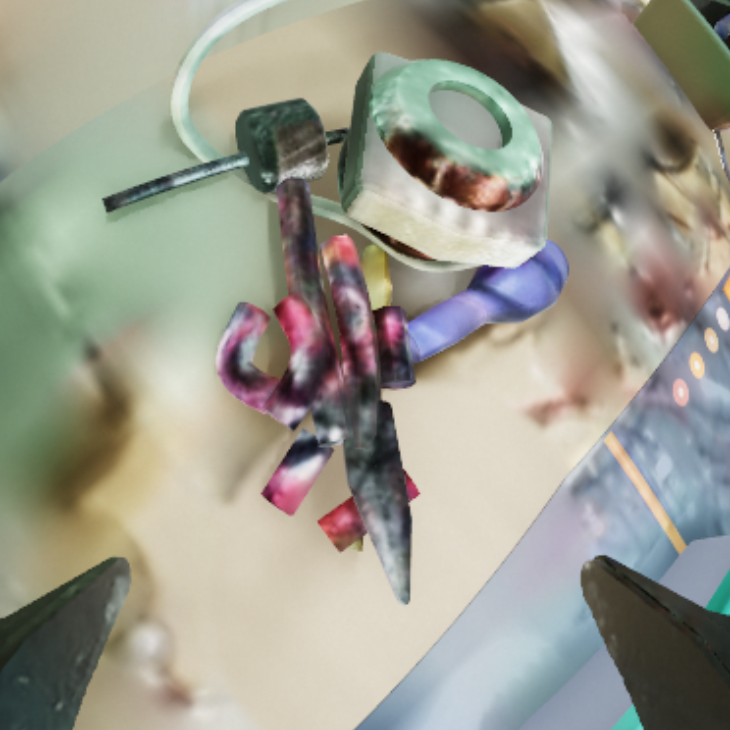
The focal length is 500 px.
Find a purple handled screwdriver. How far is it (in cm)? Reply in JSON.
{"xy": [481, 295], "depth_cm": 19.2}
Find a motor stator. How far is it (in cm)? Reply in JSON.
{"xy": [434, 187], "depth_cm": 14.9}
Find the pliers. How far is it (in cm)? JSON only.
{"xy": [365, 440], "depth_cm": 16.1}
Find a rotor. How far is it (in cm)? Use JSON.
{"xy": [297, 128], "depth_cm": 16.8}
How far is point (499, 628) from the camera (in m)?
0.20
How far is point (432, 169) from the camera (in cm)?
14.5
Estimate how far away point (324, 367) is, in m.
0.16
